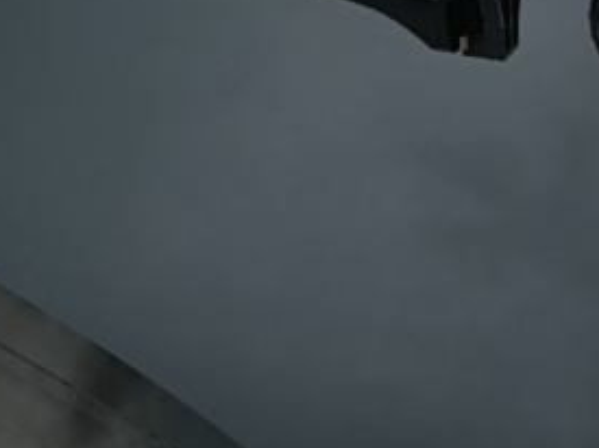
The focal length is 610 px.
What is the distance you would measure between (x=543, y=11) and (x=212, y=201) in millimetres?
386

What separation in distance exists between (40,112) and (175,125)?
210mm

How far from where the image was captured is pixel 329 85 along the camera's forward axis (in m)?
0.596

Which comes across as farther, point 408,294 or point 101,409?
point 408,294

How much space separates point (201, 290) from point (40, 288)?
24.3 centimetres

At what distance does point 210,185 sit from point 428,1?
0.447 metres

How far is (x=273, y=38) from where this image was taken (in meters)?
0.615

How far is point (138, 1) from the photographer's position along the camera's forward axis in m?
0.672

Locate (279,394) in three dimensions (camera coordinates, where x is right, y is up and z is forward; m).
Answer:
(-0.022, -0.180, 0.626)

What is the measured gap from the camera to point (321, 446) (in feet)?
2.010

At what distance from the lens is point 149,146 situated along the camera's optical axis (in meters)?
0.670

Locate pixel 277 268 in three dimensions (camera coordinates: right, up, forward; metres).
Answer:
(-0.022, -0.045, 0.621)

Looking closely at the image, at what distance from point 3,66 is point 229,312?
467 millimetres

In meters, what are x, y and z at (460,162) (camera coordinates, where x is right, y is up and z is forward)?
(0.150, 0.059, 0.555)

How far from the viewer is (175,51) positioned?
2.150ft

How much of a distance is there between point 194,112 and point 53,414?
0.620 m

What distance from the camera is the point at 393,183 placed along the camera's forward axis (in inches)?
22.75

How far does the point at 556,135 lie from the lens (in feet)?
1.718

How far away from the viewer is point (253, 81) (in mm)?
624
